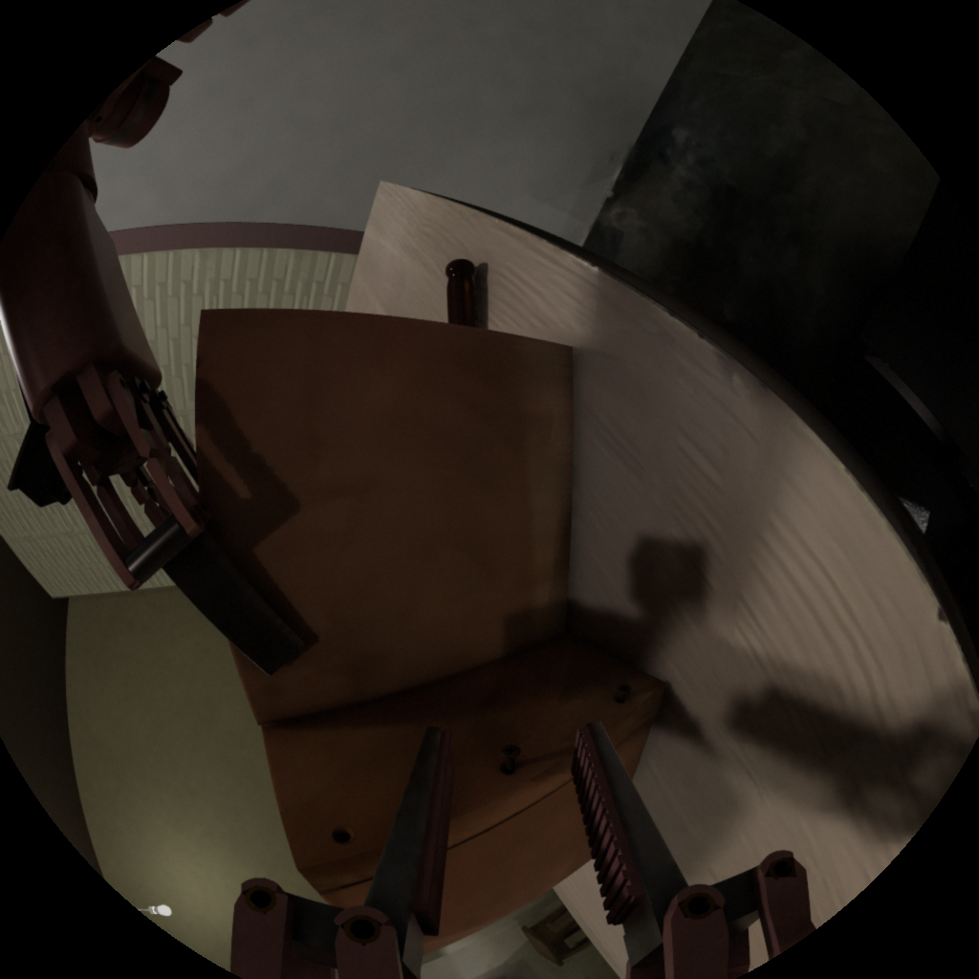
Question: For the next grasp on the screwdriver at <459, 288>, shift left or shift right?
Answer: left

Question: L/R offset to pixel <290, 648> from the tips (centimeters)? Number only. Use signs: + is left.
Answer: +8.4

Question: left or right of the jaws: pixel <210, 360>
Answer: left

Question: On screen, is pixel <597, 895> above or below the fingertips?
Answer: Below

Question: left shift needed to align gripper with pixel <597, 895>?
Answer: No

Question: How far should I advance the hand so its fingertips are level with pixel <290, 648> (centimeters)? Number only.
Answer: 3.2

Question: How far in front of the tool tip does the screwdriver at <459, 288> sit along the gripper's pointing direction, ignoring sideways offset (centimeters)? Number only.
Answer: 17.3

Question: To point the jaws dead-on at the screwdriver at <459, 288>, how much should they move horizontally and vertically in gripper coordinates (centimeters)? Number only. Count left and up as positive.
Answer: +2.9, +20.6

